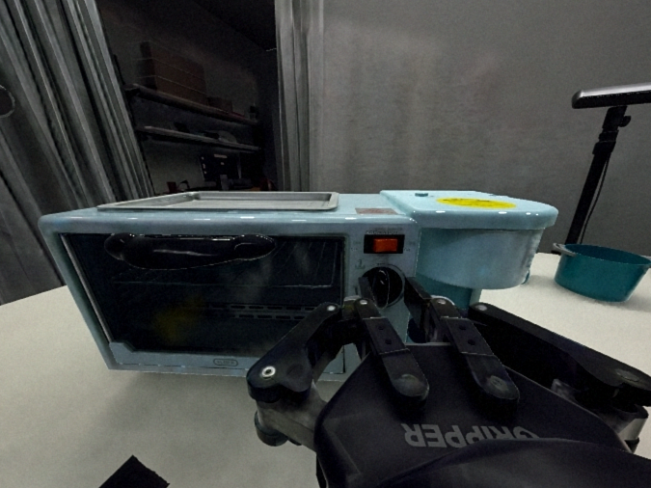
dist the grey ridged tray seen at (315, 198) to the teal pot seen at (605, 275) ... 21.7 in
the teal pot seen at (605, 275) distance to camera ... 14.9 in
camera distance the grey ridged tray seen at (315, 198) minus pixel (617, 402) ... 10.0 in
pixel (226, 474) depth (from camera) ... 7.0 in
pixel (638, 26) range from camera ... 24.0 in
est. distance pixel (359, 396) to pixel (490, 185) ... 42.7 in
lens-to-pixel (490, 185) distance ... 34.2 in
